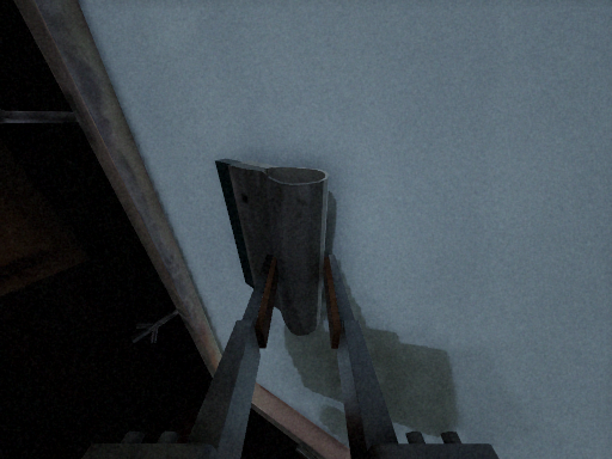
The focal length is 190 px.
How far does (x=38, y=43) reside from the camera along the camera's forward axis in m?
0.141

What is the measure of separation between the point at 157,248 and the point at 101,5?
0.204 metres

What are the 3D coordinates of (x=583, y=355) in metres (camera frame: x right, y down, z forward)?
(0.137, 0.062, 0.092)

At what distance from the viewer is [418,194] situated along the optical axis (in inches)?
3.69

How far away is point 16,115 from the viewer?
0.145 meters

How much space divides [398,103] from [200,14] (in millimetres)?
121

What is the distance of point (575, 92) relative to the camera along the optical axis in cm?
6.0

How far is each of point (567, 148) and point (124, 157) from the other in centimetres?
29.6

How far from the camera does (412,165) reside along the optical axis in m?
0.089

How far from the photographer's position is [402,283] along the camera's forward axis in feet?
0.395

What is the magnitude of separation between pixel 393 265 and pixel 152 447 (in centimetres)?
12.0

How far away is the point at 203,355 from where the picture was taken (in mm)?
349

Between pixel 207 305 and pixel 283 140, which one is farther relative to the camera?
pixel 207 305

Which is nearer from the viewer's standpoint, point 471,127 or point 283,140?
point 471,127

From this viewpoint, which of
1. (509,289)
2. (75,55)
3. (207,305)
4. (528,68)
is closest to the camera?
(528,68)

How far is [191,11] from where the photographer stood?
105mm

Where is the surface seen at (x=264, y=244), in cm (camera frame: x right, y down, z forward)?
(-2.7, 1.0, 12.0)
